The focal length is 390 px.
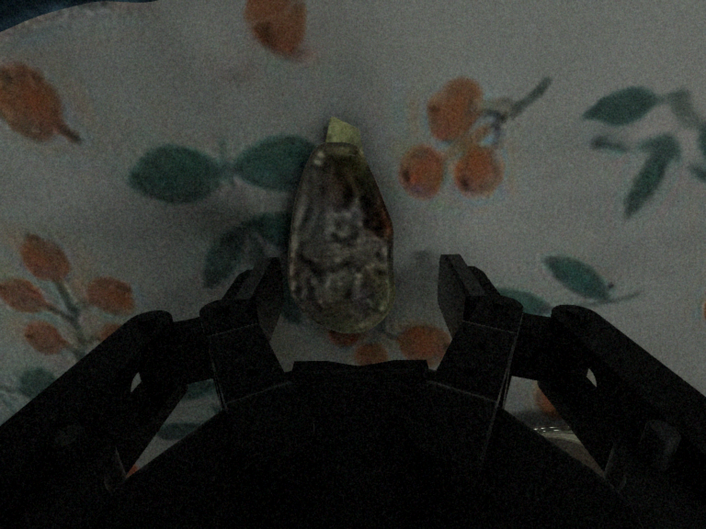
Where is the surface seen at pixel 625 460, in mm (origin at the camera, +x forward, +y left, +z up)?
(71, -50, -36)

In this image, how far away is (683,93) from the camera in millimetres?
143

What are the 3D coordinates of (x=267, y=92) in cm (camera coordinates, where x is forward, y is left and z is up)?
(14.3, 3.1, 6.4)

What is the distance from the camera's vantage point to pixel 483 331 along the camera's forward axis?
0.290 feet

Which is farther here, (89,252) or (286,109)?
(89,252)

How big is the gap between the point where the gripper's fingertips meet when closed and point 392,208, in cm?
3.2

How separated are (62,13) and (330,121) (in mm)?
98

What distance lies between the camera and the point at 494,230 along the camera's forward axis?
164 millimetres

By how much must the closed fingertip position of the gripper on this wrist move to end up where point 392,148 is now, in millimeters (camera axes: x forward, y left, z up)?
(-4, -12, 51)

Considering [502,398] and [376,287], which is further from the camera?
[376,287]

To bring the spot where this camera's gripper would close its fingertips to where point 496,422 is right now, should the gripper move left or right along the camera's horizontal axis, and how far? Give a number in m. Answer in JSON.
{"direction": "right", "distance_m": 0.024}

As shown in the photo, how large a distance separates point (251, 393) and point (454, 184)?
118 millimetres

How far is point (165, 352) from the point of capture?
4.11 inches

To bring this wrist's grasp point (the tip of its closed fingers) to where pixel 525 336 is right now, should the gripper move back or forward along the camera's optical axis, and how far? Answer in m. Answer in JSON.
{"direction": "back", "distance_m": 0.050}

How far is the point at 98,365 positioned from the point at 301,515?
2.42 inches

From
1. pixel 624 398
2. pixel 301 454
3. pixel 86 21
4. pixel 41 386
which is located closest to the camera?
pixel 301 454

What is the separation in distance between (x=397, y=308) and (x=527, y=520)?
125 millimetres

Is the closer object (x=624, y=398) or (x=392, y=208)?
(x=624, y=398)

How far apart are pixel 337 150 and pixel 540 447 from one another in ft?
0.36

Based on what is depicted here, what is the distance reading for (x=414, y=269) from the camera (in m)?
0.17

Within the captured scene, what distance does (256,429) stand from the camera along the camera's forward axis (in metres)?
0.06

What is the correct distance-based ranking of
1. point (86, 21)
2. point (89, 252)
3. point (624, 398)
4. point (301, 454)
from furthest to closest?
point (89, 252) → point (86, 21) → point (624, 398) → point (301, 454)

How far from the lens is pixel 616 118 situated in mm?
147

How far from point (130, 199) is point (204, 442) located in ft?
0.41

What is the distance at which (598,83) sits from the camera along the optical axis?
5.59 inches

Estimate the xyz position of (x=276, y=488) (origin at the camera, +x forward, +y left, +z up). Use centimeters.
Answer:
(5.8, 1.1, -3.3)

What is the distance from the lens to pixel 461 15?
0.438 feet
